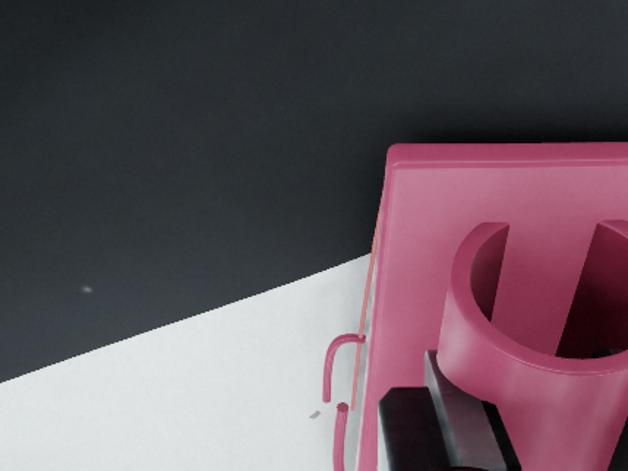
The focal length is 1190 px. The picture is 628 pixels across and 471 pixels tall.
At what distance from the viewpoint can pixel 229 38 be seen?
0.138 meters

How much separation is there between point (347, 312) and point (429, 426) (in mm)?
36

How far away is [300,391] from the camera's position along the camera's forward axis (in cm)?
19.3

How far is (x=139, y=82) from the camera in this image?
0.468ft

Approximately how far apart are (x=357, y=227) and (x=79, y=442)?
7.3 centimetres

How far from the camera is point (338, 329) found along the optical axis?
0.181m

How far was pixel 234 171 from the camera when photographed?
0.504 feet

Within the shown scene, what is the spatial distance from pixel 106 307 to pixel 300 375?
35 mm

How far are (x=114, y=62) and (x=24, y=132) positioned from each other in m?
0.017

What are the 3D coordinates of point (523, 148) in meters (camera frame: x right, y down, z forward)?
(0.025, -0.010, 0.144)

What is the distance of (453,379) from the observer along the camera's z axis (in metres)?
0.148

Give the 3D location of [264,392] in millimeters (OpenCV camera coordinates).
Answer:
(-8, 26, 193)

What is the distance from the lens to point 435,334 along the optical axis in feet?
0.544

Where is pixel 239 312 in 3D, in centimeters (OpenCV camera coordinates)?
(-1.1, 1.2, 17.8)

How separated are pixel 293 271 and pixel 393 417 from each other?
3.0cm

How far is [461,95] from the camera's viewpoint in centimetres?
14.5

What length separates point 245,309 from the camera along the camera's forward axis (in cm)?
17.7
